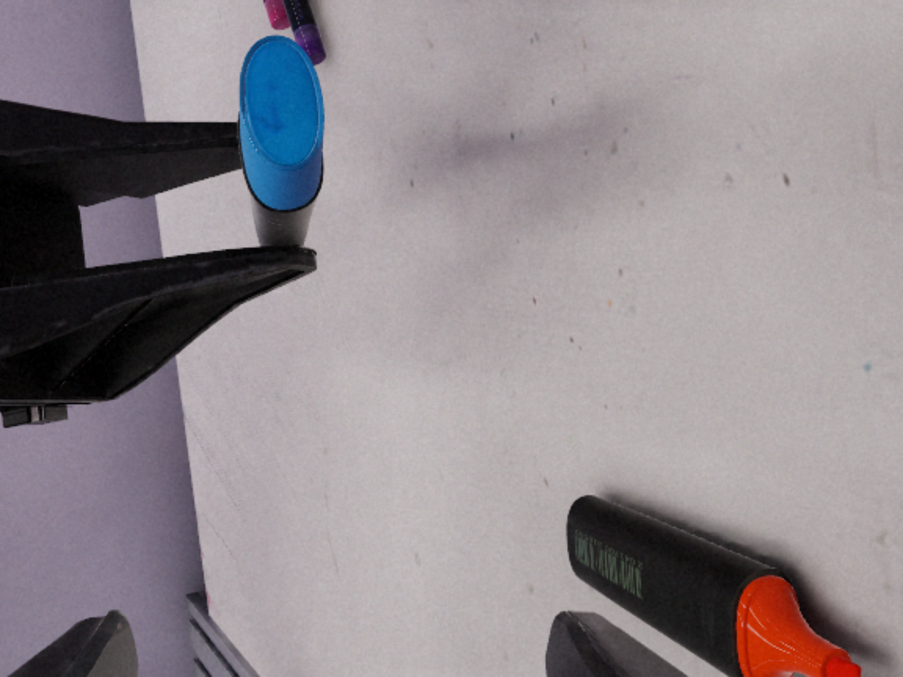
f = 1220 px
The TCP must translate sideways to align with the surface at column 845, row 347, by 10 cm right.
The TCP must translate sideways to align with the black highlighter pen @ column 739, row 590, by 9 cm right.
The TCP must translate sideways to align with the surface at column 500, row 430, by 6 cm right.
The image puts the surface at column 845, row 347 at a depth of 24 cm.
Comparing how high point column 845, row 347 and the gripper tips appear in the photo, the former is higher.
